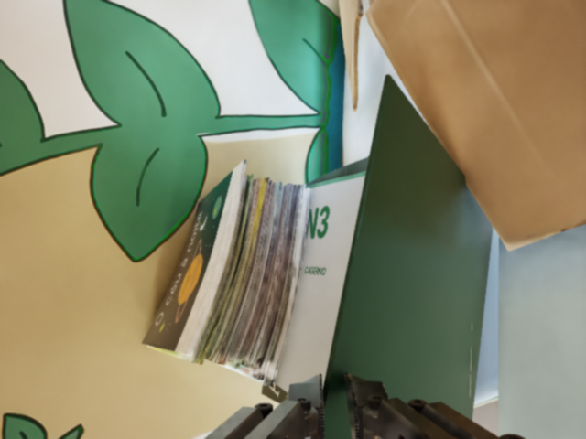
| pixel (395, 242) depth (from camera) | 26.8cm |
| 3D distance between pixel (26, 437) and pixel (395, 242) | 55.2cm |
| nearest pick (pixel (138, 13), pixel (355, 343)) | pixel (355, 343) |
